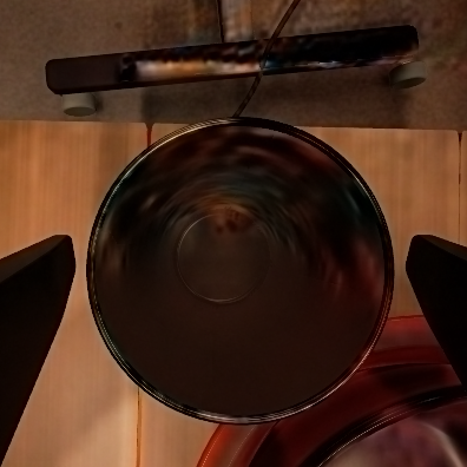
[request] distance from camera to the dark brown cup seen at (x=270, y=263)? Reply in plain English.
[reply] 195 millimeters from the camera.
[request] My fingers vs the point at (x=255, y=196): how far apart, left to right? Reply in plain English.
[reply] Roughly 11 millimeters right.
[request] How big is the gap between the gripper tips and the point at (x=152, y=318)? Reply in plain English.
[reply] roughly 45 millimeters
[request] is the dark brown cup seen at (x=270, y=263) on the gripper's right side
Write 1 for yes and 0 for no.
[reply] 1
[request] The point at (x=169, y=341) left of the gripper? Write 1 for yes and 0 for no.
[reply] 1
[request] Estimate how much forward motion is left before the fingertips draw level with the point at (x=169, y=341). Reply in plain English.
[reply] About 10 millimeters, forward only.
[request] Given the wrist camera frame, should the end effector be moved up or down to point directly at the dark brown cup seen at (x=270, y=263)? Reply in plain English.
[reply] Down, in its own frame.
